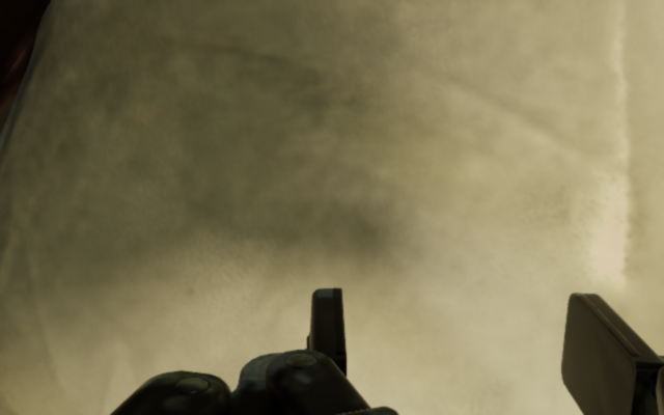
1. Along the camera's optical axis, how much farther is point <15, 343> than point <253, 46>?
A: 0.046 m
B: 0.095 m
A
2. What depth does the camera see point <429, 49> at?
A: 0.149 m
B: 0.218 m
B
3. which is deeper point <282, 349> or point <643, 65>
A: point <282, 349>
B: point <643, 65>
A
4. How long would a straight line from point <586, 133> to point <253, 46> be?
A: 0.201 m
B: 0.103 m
B
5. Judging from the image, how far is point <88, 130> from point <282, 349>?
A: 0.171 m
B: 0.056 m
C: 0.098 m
C
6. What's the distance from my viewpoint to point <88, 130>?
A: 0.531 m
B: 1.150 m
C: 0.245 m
C
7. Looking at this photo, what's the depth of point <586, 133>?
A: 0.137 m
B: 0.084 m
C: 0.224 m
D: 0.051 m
C
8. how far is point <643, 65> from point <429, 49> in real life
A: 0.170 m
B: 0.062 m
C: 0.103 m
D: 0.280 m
B
